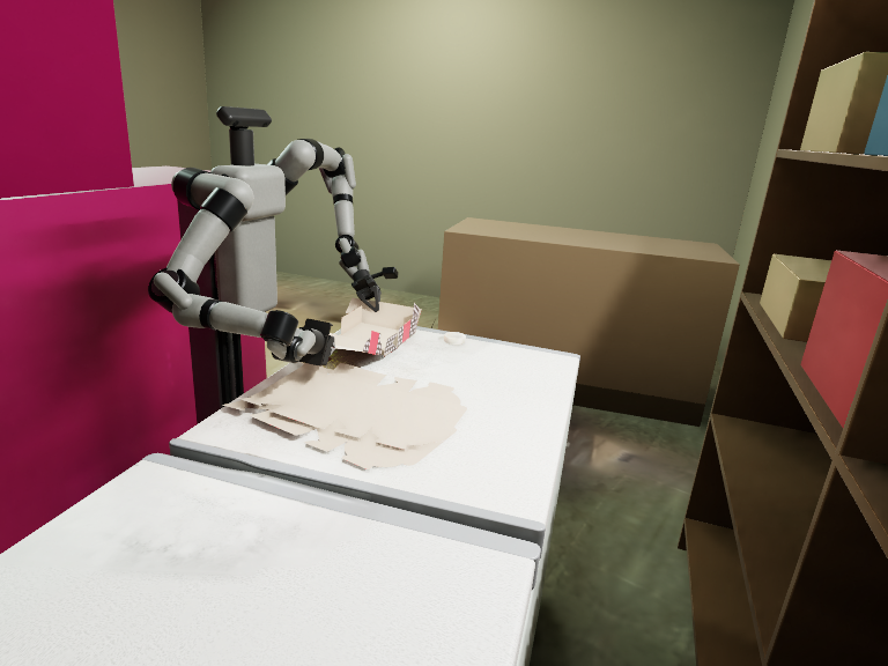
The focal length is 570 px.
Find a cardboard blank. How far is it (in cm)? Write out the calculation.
Pixel: (315, 406)
Edges: (271, 384), (456, 423)
Size in the image = sqrt((456 - 271)^2 + (423 - 384)^2) = 189 px
Real size: about 43.8 cm
Distance = focal length * real size / size in the image = 570 * 43.8 / 189 = 132.1 cm
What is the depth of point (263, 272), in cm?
161.6
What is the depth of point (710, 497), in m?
2.063
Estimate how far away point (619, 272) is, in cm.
296.7
